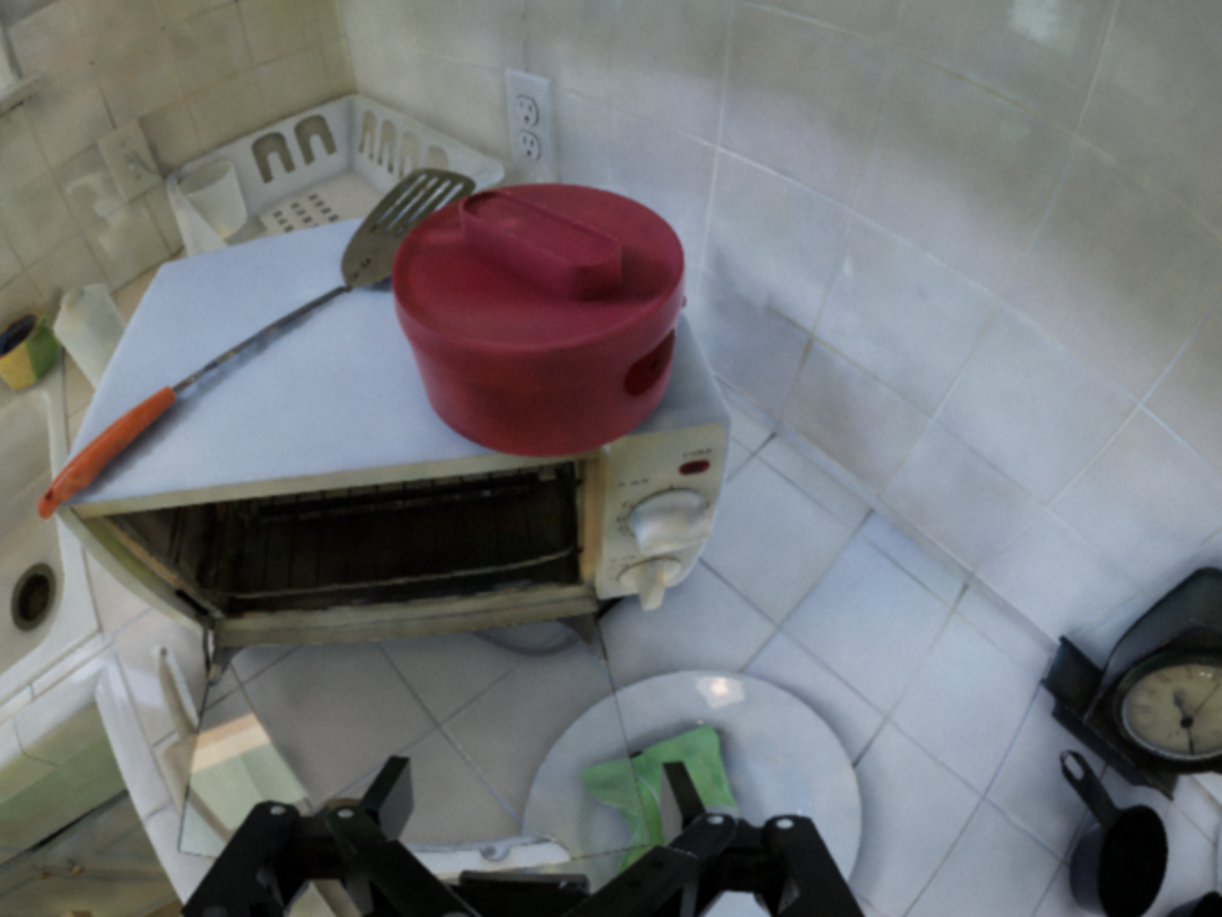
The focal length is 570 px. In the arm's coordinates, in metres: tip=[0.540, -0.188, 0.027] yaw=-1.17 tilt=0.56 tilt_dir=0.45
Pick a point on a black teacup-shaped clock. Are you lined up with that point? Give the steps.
Black teacup-shaped clock: at (1124, 691)
Going straight down, the gripper lands at: (551, 782)
Gap right in the picture ≈ 0.408 m
Gap up in the picture ≈ -0.023 m (as if seen from straight overhead; perspective puts the point's pixel above the landing spot)
Picture right, in the arm's axes = (cos(yaw), sin(yaw)) = (cos(-1.17), sin(-1.17)) = (0.390, -0.921)
Picture up, in the arm's axes = (-sin(yaw), cos(yaw)) = (0.921, 0.390)
Move = gap right × picture right + gap up × picture up = 0.408 × (0.390, -0.921) + (-0.023) × (0.921, 0.390) = (0.138, -0.385) m
New position = tip + move = (0.540, -0.188) + (0.138, -0.385) = (0.678, -0.573) m
Distance to move = √(0.138² + (-0.385)²) = 0.409 m
Lined up (within 0.02 m)? 0.409 ≥ 0.02, so no
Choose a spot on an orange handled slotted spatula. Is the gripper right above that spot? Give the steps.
Orange handled slotted spatula: at (365, 246)
Going straight down, the gripper lands at: (551, 782)
Gap right in the picture ≈ -0.109 m
Gap up in the picture ≈ 0.266 m
Picture right, in the arm's axes = (cos(yaw), sin(yaw)) = (cos(-1.17), sin(-1.17)) = (0.390, -0.921)
Picture up, in the arm's axes = (-sin(yaw), cos(yaw)) = (0.921, 0.390)
Move = gap right × picture right + gap up × picture up = -0.109 × (0.390, -0.921) + 0.266 × (0.921, 0.390) = (0.202, 0.204) m
New position = tip + move = (0.540, -0.188) + (0.202, 0.204) = (0.742, 0.016) m
Distance to move = √(0.202² + 0.204²) = 0.287 m
Lined up (within 0.02 m)? 0.287 ≥ 0.02, so no
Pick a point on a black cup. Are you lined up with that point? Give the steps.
Black cup: at (1086, 770)
Going straight down, the gripper lands at: (551, 782)
Gap right in the picture ≈ 0.384 m
Gap up in the picture ≈ -0.070 m (as if seen from straight overhead; perspective puts the point's pixel above the landing spot)
Picture right, in the arm's axes = (cos(yaw), sin(yaw)) = (cos(-1.17), sin(-1.17)) = (0.390, -0.921)
Picture up, in the arm's axes = (-sin(yaw), cos(yaw)) = (0.921, 0.390)
Move = gap right × picture right + gap up × picture up = 0.384 × (0.390, -0.921) + (-0.070) × (0.921, 0.390) = (0.085, -0.381) m
New position = tip + move = (0.540, -0.188) + (0.085, -0.381) = (0.625, -0.569) m
Distance to move = √(0.085² + (-0.381)²) = 0.390 m
Lined up (within 0.02 m)? 0.390 ≥ 0.02, so no
